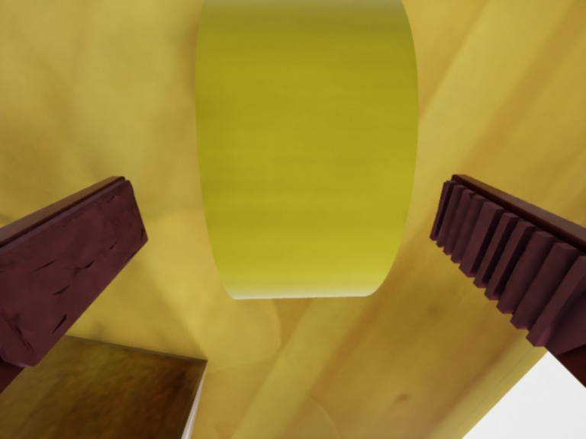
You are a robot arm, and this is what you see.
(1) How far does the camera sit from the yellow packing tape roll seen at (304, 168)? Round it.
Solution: 6 cm
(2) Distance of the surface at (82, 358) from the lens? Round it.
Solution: 20 cm
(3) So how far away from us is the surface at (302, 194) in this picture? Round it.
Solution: 6 cm
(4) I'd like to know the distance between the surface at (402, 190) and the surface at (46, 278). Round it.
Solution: 8 cm
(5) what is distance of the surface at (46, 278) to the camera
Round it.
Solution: 5 cm
